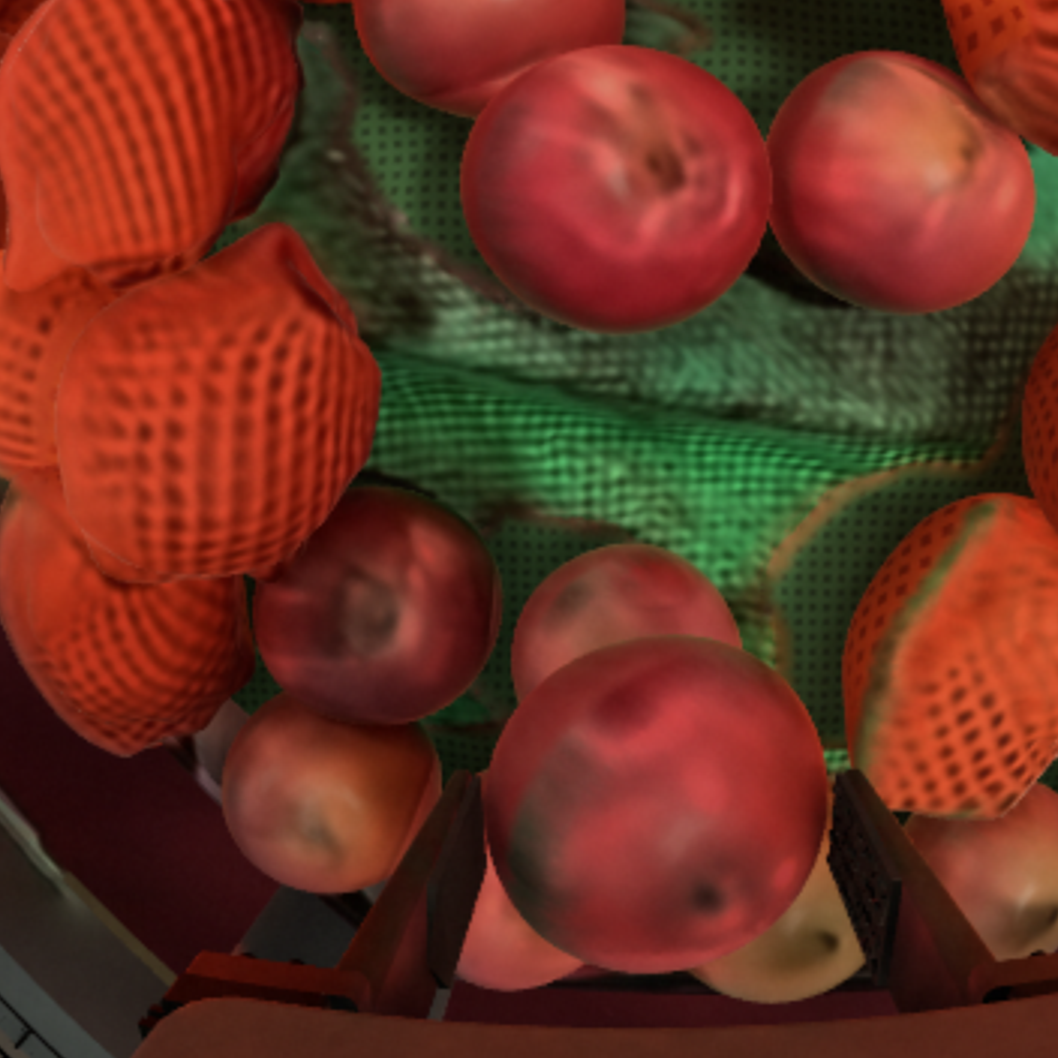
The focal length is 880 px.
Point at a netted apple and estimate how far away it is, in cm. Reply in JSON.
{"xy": [250, 395], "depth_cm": 21.2}
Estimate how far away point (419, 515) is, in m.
0.284
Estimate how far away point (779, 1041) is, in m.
0.089
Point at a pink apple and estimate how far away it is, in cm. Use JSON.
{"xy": [479, 10], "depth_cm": 19.6}
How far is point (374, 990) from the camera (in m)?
0.113
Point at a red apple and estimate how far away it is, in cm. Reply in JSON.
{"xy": [701, 761], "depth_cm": 17.2}
